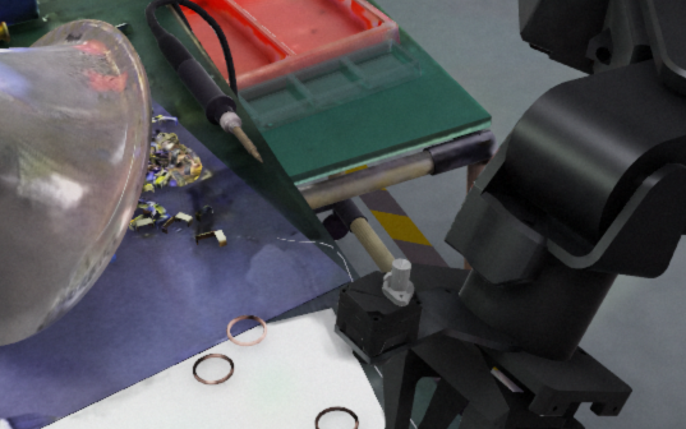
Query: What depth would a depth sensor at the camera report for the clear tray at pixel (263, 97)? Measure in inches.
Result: Around 61.8 in.
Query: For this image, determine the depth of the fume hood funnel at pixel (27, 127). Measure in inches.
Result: About 27.2 in from the camera.
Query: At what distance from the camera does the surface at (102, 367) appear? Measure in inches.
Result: It's about 29.4 in away.
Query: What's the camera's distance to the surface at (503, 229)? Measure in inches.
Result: 22.1 in from the camera.
